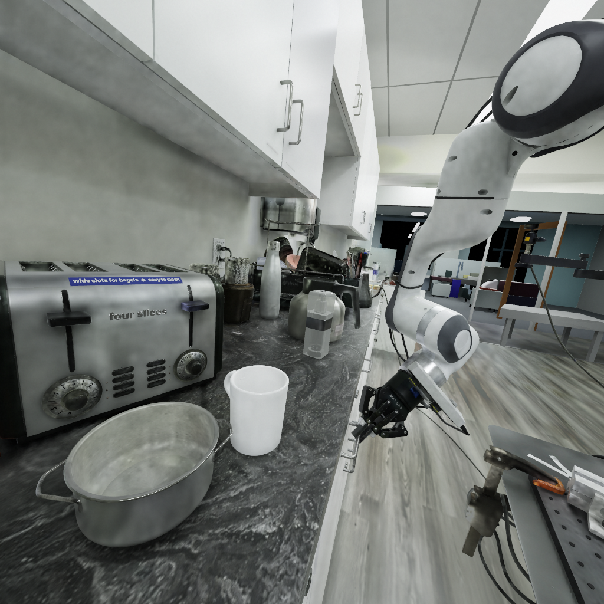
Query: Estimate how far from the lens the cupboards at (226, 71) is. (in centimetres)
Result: 43.8 cm
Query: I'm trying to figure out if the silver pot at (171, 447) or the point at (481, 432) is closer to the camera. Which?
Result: the silver pot at (171, 447)
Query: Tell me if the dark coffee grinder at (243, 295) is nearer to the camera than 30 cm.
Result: no
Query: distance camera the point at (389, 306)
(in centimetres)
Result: 60.5 cm
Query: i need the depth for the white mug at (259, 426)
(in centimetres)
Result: 29.4 cm
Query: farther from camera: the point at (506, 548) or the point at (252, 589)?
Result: the point at (506, 548)
